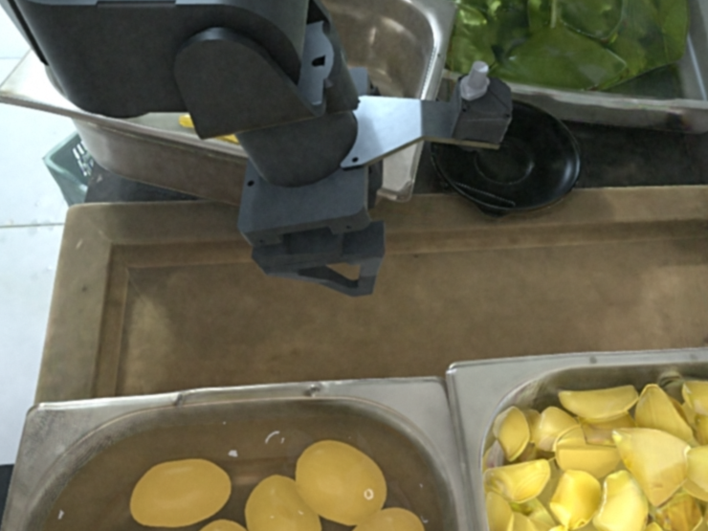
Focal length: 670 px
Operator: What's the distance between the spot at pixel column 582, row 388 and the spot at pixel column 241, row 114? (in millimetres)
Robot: 320 mm
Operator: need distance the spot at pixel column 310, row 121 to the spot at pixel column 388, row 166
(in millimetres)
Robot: 208 mm
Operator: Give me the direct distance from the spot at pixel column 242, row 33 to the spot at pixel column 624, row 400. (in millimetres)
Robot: 360 mm
